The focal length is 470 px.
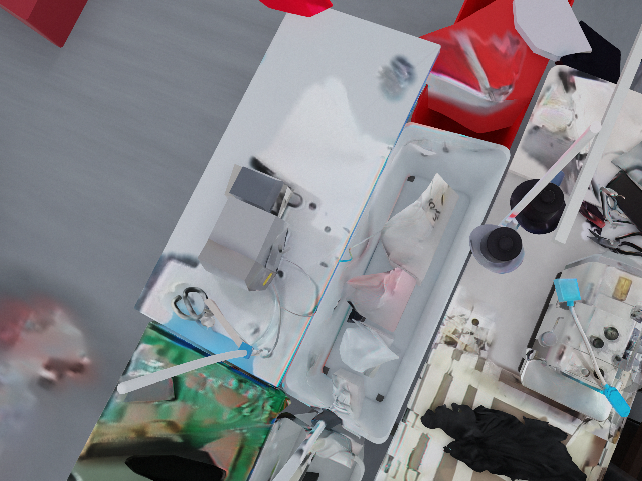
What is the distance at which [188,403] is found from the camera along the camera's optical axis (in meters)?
1.44

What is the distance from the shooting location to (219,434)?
1.41 m

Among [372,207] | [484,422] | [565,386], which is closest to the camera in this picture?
[565,386]

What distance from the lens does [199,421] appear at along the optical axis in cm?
142.4

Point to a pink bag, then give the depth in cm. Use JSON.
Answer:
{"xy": [392, 295], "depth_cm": 154.0}

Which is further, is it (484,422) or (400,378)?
(400,378)

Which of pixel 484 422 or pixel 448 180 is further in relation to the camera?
pixel 448 180

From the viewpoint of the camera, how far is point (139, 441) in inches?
56.98

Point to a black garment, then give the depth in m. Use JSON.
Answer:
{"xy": [521, 459], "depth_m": 1.239}

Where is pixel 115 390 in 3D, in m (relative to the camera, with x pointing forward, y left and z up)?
(1.490, 0.655, -0.478)

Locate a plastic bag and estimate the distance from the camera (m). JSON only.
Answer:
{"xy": [370, 340], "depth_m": 1.470}

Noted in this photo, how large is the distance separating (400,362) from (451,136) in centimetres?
82.0

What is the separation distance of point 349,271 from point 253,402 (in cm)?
52.5

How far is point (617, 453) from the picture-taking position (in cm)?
169.8

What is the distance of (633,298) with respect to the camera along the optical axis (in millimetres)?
1068

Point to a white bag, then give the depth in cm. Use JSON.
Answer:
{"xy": [413, 230], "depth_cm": 147.8}

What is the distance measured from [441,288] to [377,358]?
1.092 ft

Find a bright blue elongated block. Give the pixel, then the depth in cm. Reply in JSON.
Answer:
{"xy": [623, 407], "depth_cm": 104.5}

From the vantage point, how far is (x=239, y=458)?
138.1 cm

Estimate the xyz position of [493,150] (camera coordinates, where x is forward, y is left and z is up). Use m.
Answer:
(1.445, -0.535, 0.279)

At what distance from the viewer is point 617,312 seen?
1.07 m

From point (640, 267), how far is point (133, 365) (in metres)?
1.45
